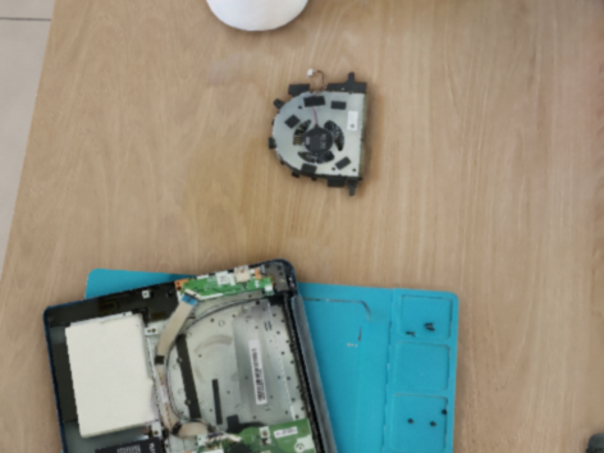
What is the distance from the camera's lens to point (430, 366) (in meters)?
1.477

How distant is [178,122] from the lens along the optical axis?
1.594 metres

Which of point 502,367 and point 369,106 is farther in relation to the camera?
point 369,106

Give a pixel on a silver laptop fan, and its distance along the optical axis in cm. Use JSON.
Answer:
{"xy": [315, 136], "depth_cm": 157.3}

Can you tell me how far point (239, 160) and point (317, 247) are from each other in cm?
12.0

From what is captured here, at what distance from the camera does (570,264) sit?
1.524m

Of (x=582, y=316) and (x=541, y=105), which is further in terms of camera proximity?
(x=541, y=105)

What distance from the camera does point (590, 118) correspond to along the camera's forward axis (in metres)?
1.593

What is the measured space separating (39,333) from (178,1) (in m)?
0.383

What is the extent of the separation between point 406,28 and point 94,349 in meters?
0.462

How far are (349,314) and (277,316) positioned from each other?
6.9 centimetres

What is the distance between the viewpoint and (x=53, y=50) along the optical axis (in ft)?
5.352

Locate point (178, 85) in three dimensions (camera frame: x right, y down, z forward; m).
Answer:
(-0.123, -0.141, 1.613)

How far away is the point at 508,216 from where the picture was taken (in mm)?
1546

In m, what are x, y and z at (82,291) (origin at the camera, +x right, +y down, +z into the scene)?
(-0.206, 0.061, 1.515)

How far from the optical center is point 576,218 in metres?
1.545

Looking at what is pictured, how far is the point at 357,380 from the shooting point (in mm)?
1472
